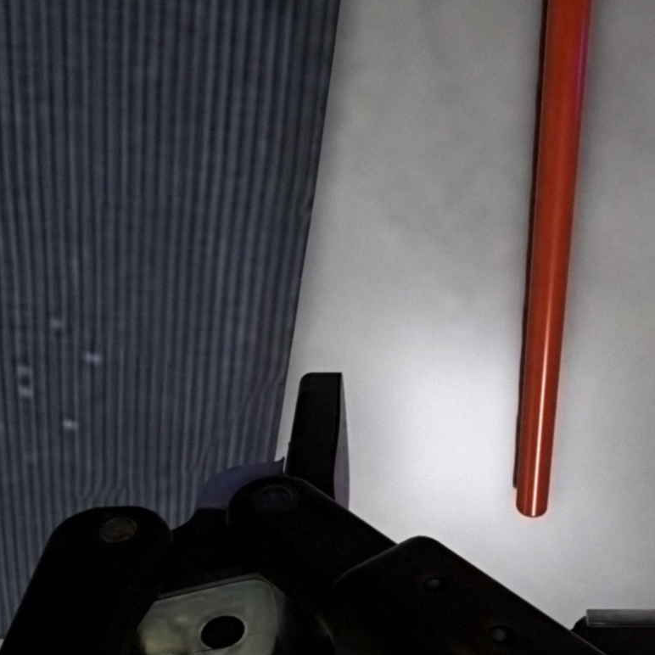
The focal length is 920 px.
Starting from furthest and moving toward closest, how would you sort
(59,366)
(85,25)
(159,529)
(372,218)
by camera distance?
(59,366), (372,218), (85,25), (159,529)

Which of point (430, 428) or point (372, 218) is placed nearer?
point (372, 218)

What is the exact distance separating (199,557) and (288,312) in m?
0.116

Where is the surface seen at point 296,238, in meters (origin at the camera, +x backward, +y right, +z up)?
(-0.211, -0.007, 0.021)

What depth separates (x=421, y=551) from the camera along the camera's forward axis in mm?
94

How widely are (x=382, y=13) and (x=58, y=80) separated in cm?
7.0

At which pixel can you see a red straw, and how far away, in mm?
(561, 36), 178 mm

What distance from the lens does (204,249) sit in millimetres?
214

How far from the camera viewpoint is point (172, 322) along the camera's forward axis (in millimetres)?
226

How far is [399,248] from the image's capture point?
0.215 m

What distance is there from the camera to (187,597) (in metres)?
0.108

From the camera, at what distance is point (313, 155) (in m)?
0.200

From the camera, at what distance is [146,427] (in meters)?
0.246

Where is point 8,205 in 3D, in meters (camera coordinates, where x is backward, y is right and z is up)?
(-0.210, -0.073, 0.028)

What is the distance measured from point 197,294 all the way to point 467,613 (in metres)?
0.148

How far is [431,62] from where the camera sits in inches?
7.49

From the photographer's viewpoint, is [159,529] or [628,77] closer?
[159,529]

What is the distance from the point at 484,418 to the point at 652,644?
0.503ft
